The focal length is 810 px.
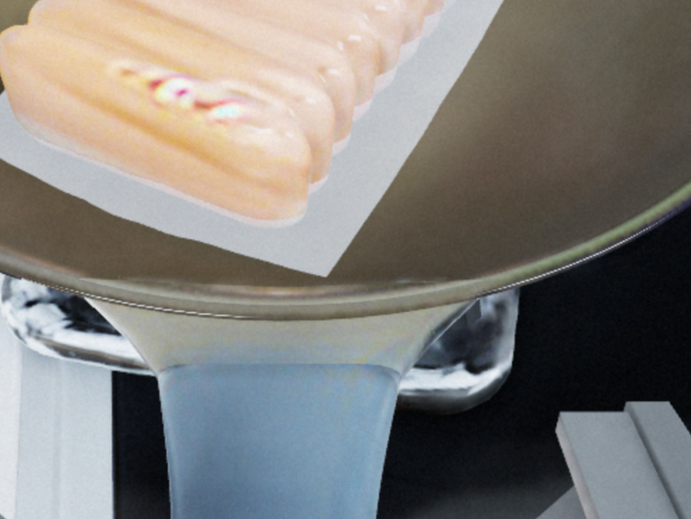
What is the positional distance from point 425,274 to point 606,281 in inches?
6.85

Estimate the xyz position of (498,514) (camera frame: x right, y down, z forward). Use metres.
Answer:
(0.060, 0.100, 0.326)

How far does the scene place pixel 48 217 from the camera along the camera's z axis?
0.250 meters

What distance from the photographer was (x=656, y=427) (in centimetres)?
8.9

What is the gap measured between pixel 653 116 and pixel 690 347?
0.137 m

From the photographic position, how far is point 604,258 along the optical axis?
383 millimetres

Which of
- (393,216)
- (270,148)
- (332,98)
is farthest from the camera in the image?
(393,216)

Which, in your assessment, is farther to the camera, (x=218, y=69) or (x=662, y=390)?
(x=662, y=390)

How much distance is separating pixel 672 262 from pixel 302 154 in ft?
0.737

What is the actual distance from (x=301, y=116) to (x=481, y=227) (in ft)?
0.234

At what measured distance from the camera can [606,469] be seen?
8.5 cm

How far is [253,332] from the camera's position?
0.180 meters

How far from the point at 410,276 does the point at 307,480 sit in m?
0.086

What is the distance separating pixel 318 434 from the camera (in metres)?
0.167

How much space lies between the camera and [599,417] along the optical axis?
0.298ft

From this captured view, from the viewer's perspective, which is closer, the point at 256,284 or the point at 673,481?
the point at 673,481

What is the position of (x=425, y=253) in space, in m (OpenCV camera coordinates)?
(0.025, -0.002, 0.257)

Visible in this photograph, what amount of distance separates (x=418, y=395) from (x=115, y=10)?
0.625ft

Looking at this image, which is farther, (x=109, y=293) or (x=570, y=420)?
(x=109, y=293)

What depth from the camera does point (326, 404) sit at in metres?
0.170

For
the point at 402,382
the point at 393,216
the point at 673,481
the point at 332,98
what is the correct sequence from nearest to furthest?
1. the point at 673,481
2. the point at 332,98
3. the point at 393,216
4. the point at 402,382

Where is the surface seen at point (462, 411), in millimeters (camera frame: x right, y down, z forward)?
(48, 63, 345)

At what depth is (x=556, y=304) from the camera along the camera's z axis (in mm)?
370
